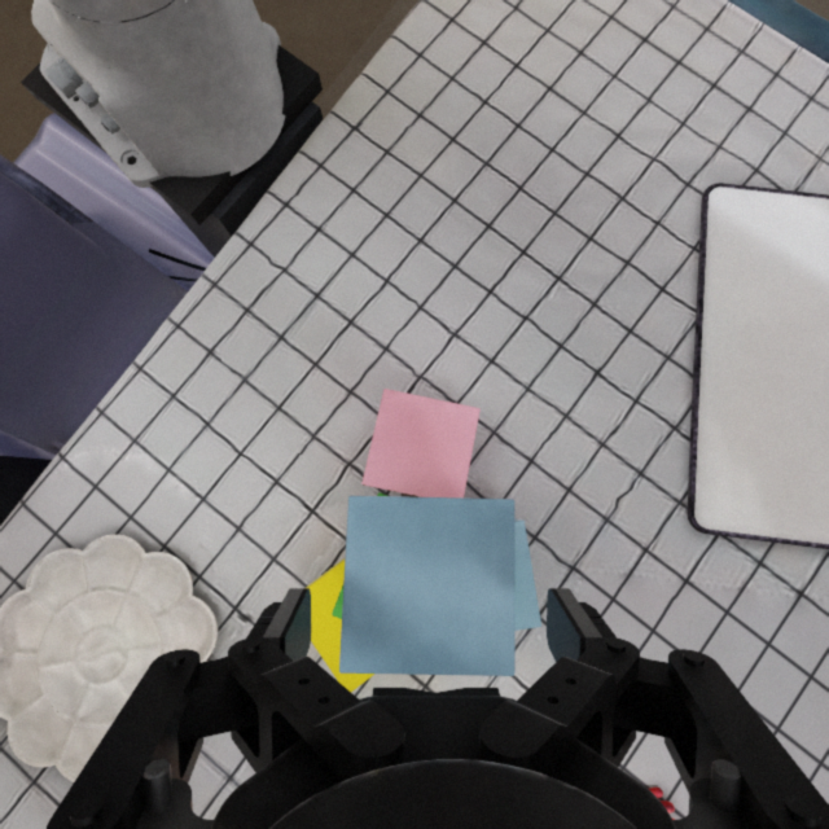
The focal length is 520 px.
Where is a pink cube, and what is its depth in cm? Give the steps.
Pixel: (406, 442)
Edges: (373, 436), (471, 456)
Span in the image = √((471 − 373)² + (456 − 436)²) = 100 px
Real span ≈ 6.9 cm
Distance = focal length × real span ÷ span in the image = 520 × 6.9 ÷ 100 = 35.9 cm
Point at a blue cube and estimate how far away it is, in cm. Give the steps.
Pixel: (430, 595)
Edges: (427, 674), (430, 497)
Span in the image = √((430 − 427)² + (674 − 497)²) = 177 px
Real span ≈ 7.0 cm
Distance = focal length × real span ÷ span in the image = 520 × 7.0 ÷ 177 = 20.6 cm
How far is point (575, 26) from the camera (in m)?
0.489
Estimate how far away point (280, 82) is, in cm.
46.1
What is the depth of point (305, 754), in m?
0.107
